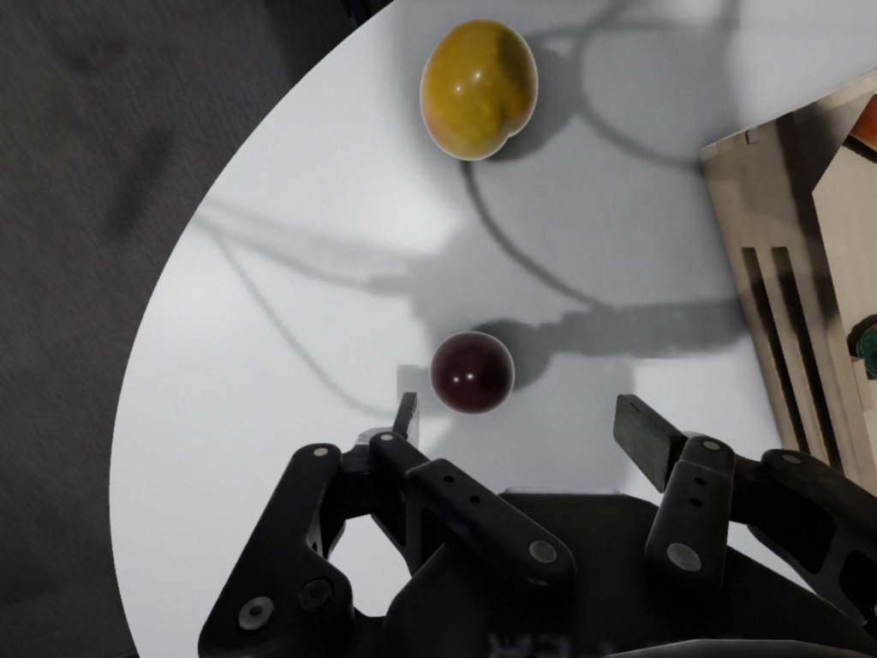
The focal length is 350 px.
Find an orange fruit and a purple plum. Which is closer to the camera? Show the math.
Orange fruit: pixel (484, 104), depth ≈ 16.6 cm
Purple plum: pixel (484, 386), depth ≈ 19.7 cm
Compare the depths: 16.6 < 19.7
Closer to the camera: orange fruit
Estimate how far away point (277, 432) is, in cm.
26.3
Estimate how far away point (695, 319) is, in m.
0.237
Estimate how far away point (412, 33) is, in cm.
20.5
